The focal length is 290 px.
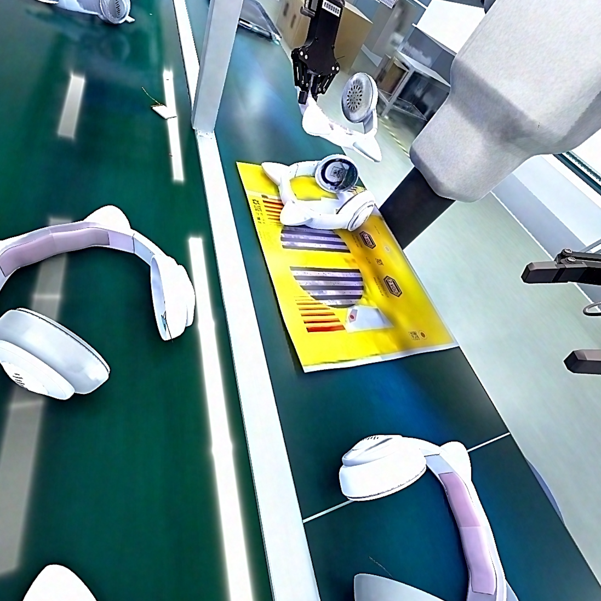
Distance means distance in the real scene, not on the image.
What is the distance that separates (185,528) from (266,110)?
0.893 metres

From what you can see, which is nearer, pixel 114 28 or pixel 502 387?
pixel 114 28

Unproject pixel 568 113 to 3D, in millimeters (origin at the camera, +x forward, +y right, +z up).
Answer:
(466, 420, 298)

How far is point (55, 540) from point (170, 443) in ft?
0.321

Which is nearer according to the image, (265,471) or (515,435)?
(265,471)

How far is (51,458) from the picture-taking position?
0.250 meters

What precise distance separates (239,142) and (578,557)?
89.3 centimetres

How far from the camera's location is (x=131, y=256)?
37.7 centimetres

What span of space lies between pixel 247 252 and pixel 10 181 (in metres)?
0.321

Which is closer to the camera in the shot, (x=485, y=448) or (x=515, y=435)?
(x=485, y=448)

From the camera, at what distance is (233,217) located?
19.61 inches

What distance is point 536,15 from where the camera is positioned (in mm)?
453

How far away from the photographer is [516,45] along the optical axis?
47.7 centimetres

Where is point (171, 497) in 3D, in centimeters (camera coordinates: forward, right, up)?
(27.5, -11.8, -17.7)

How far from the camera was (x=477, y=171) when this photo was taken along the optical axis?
0.588m

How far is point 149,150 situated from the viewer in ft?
1.631

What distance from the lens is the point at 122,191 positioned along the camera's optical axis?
425mm

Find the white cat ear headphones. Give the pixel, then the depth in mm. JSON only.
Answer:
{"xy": [362, 99], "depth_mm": 593}
